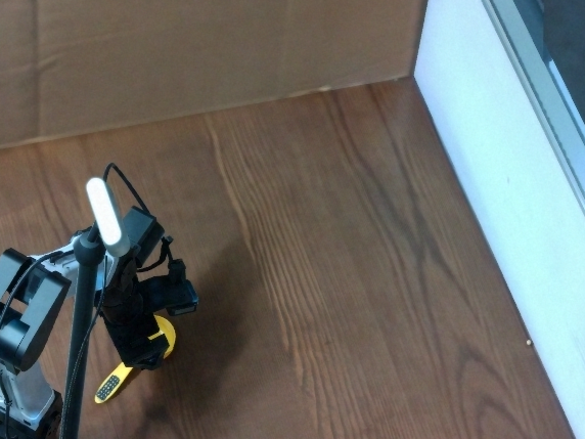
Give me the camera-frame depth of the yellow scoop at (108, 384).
3.57 m
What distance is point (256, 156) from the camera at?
3.85 m
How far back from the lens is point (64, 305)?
3.66 m
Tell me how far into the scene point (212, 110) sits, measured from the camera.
3.90 m
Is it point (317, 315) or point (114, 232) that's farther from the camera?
point (317, 315)
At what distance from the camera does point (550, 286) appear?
3.58 m
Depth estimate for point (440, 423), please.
3.60 m
